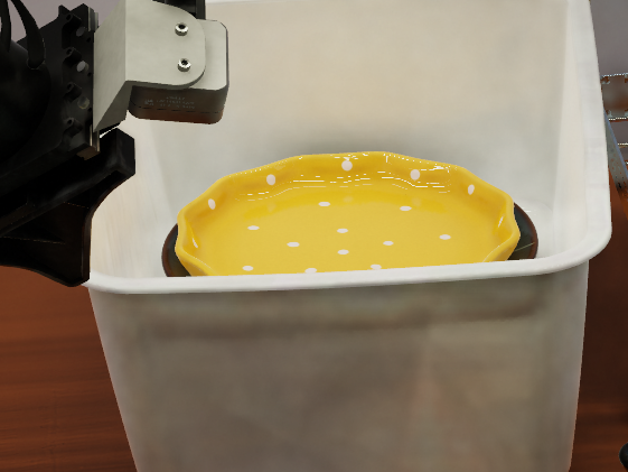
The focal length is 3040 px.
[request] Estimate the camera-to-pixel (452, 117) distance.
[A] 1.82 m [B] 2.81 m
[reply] A
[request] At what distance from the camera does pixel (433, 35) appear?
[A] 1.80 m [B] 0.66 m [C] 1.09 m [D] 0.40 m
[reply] A
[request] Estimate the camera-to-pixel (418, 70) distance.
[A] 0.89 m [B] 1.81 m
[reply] B
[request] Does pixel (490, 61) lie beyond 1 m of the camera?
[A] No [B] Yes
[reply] B
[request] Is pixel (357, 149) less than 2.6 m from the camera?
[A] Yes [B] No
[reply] A
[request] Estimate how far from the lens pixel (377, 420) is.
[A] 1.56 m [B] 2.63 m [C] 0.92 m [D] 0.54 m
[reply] A
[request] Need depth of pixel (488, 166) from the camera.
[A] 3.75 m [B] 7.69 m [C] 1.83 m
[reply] C
